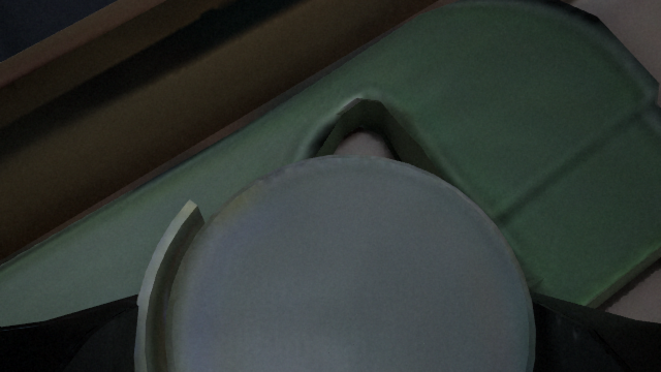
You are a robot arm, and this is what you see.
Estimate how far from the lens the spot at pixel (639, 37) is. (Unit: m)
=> Somewhere near 0.187 metres.
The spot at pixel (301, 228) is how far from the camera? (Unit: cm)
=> About 9.1 centimetres.
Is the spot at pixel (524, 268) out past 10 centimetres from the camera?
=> Yep
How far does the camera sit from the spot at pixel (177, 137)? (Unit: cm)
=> Maybe 17.1 centimetres.
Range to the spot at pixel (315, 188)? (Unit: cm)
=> Roughly 9.3 centimetres.
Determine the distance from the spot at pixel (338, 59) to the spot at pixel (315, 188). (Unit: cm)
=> About 9.7 centimetres, straight-line.
